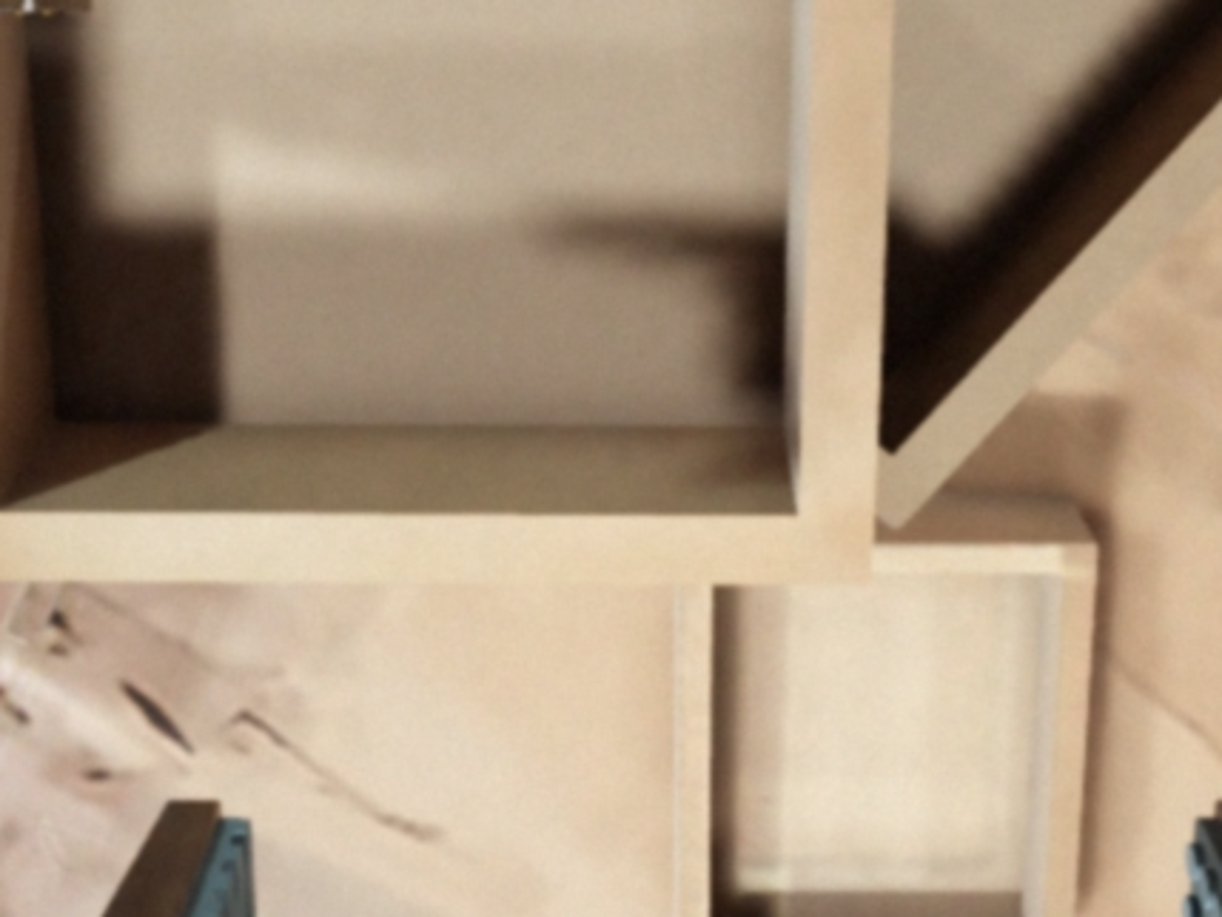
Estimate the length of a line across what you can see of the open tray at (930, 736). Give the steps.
True size ≈ 12.8 cm
Edges: (675, 766), (1081, 766)
Size in pixels = 1081 - 675 = 406 px
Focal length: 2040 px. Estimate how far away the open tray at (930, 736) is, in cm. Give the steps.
Distance = focal length · true size / size in pixels = 2040 · 12.8 / 406 = 64.3 cm
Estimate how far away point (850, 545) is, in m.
0.275
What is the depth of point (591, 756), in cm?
68.8
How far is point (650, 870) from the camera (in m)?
0.700
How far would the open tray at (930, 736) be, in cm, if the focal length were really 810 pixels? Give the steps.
Distance = focal length · true size / size in pixels = 810 · 12.8 / 406 = 25.5 cm
